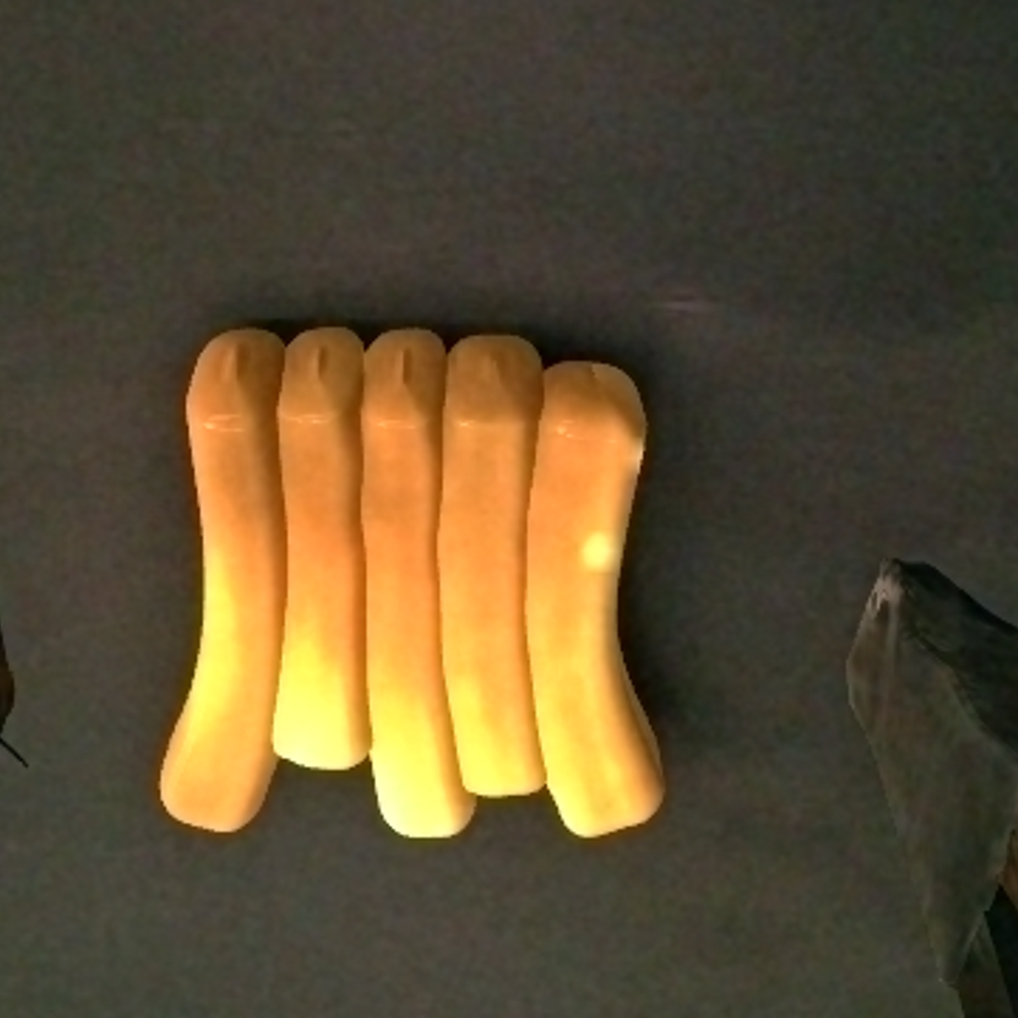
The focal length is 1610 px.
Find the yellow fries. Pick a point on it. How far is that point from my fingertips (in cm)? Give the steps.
Where the fingertips would meet: at (438, 594), depth ≈ 13.0 cm
Yellow fries: at (435, 523), depth ≈ 15.3 cm
Ahead = object depth − fingertip depth = 15.3 − 13.0 = 2.3 cm
Right of the fingertips ≈ 0.0 cm
Down from the fingertips ≈ -0.4 cm
Straight-line distance = √(ahead² + right² + down²) = √(2.3² + 0.0² + (-0.4)²) = 2.3 cm
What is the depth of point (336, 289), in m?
0.153
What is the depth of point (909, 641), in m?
0.117
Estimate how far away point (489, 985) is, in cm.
21.3
